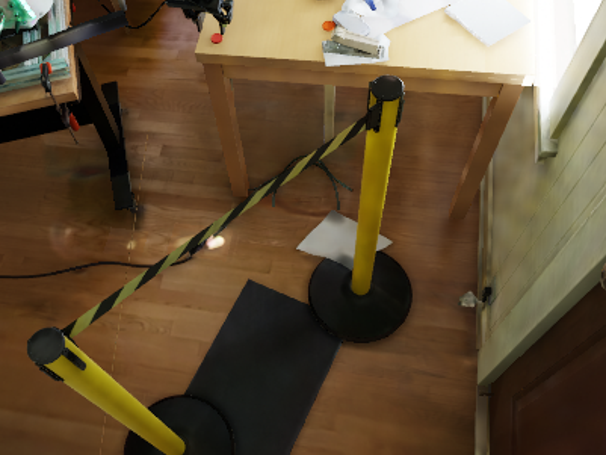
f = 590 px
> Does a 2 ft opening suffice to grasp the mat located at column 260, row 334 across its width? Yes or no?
yes
